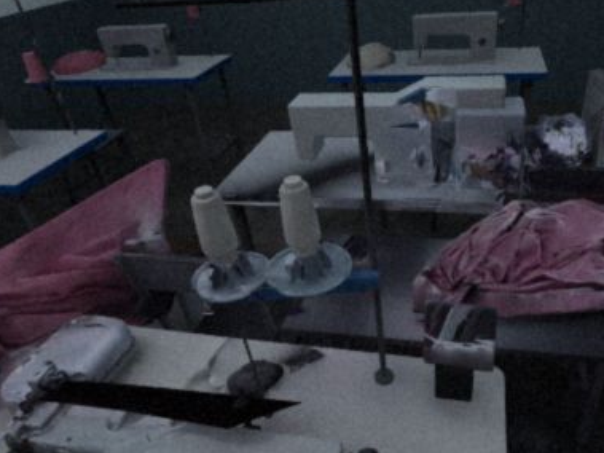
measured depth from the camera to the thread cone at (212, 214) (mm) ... 749
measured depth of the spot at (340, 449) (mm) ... 562
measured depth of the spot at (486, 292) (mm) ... 1183
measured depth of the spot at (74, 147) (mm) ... 2328
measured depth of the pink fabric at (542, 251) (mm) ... 1178
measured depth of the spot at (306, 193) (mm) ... 721
